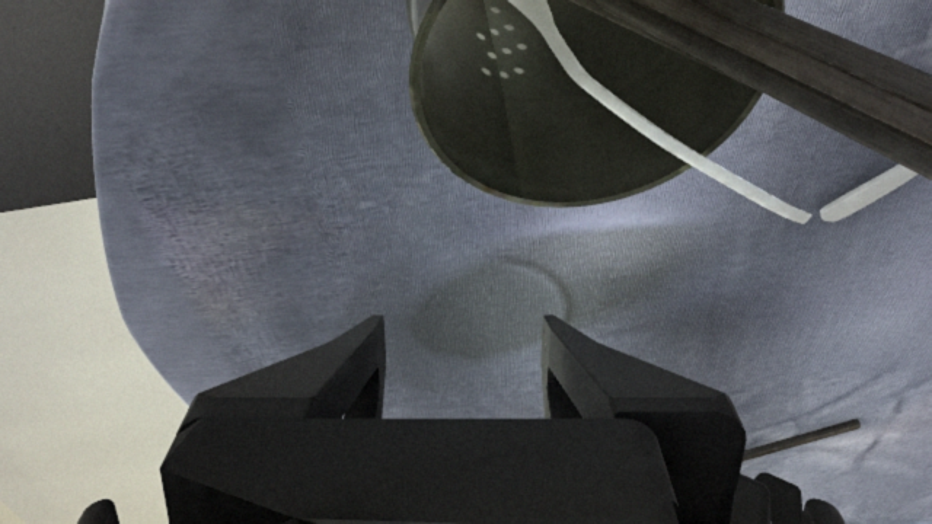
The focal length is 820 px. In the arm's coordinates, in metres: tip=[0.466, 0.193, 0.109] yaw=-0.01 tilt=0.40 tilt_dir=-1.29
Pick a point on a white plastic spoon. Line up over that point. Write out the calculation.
White plastic spoon: at (887, 179)
Spot straight below the gripper: (416, 13)
Offset right in the picture ~ 0.210 m
Offset up in the picture ~ -0.094 m
Picture right, in the arm's axes = (cos(yaw), sin(yaw)) = (cos(-0.01), sin(-0.01)) = (1.000, -0.010)
Picture up, in the arm's axes = (-sin(yaw), cos(yaw)) = (0.010, 1.000)
Move = offset right * picture right + offset up * picture up = 0.210 * (1.000, -0.010) + (-0.094) * (0.010, 1.000) = (0.209, -0.096) m
Target = tip + move = (0.466, 0.193) + (0.209, -0.096) = (0.675, 0.097) m
Distance to move = sqrt(0.209**2 + (-0.096)**2) = 0.230 m
Lined up already (within 0.02 m)? 0.230 >= 0.02, so no
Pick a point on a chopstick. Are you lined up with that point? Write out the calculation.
Chopstick: at (806, 73)
Spot straight below the gripper: (416, 13)
Offset right in the picture ~ 0.077 m
Offset up in the picture ~ 0.058 m (as if seen from straight overhead; perspective puts the point's pixel below the landing spot)
Picture right, in the arm's axes = (cos(yaw), sin(yaw)) = (cos(-0.01), sin(-0.01)) = (1.000, -0.010)
Picture up, in the arm's axes = (-sin(yaw), cos(yaw)) = (0.010, 1.000)
Move = offset right * picture right + offset up * picture up = 0.077 * (1.000, -0.010) + 0.058 * (0.010, 1.000) = (0.078, 0.057) m
Target = tip + move = (0.466, 0.193) + (0.078, 0.057) = (0.544, 0.250) m
Distance to move = sqrt(0.078**2 + 0.057**2) = 0.097 m
Lined up (within 0.02 m)? 0.097 >= 0.02, so no
